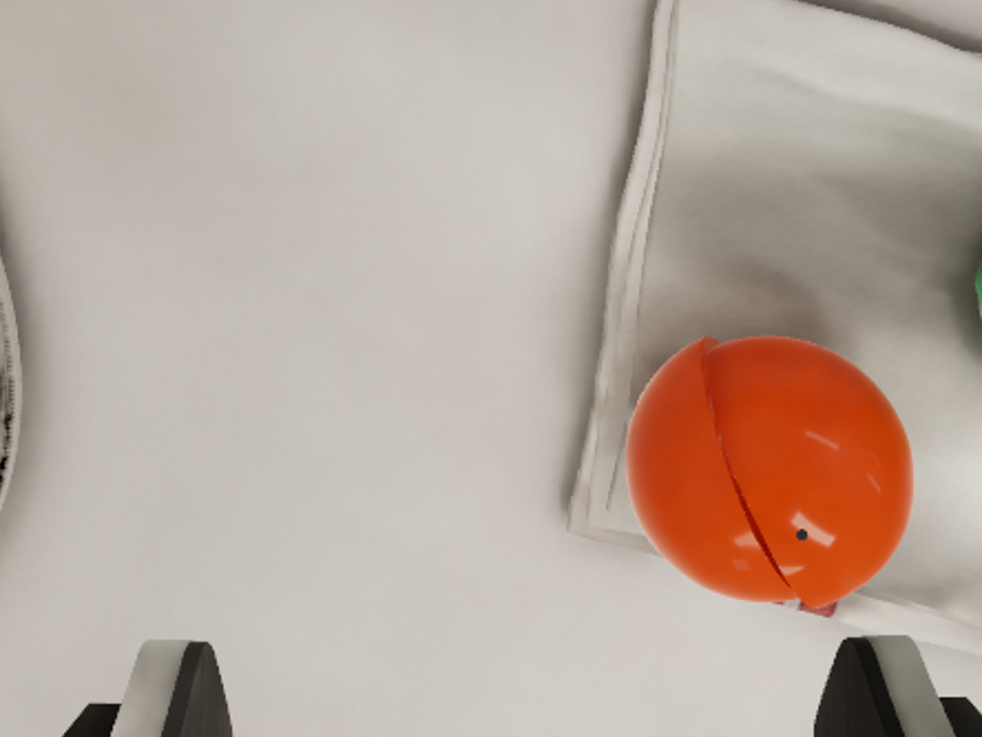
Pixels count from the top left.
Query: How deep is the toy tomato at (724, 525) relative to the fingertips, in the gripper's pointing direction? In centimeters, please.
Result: about 7.4 centimeters
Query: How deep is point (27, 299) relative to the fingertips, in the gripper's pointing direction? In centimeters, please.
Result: about 13.8 centimeters
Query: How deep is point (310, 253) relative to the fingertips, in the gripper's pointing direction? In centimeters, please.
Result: about 13.8 centimeters
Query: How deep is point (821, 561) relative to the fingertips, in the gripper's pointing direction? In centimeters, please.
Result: about 6.9 centimeters
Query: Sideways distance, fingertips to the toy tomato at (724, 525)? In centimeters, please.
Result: right by 4.4 centimeters
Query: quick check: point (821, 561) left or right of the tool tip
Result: right
